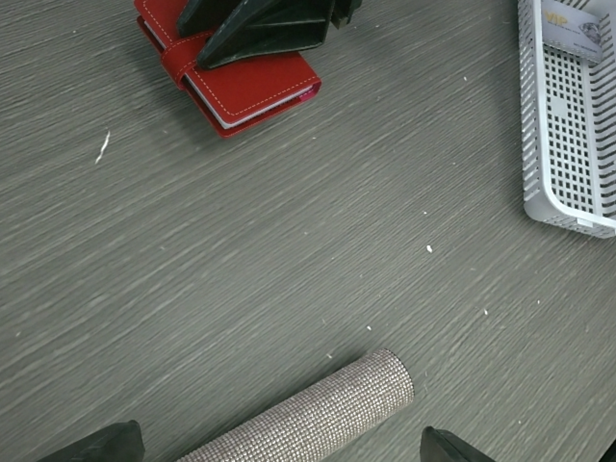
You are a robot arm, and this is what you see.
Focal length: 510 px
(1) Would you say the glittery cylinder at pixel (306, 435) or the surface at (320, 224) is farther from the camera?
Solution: the surface at (320, 224)
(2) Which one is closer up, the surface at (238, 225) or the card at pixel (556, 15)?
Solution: the surface at (238, 225)
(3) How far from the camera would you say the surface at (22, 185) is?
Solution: around 32.0 cm
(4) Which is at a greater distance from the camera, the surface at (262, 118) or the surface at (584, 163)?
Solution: the surface at (584, 163)
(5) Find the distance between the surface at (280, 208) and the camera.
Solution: around 36.2 cm
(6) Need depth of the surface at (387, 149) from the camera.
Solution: around 40.6 cm
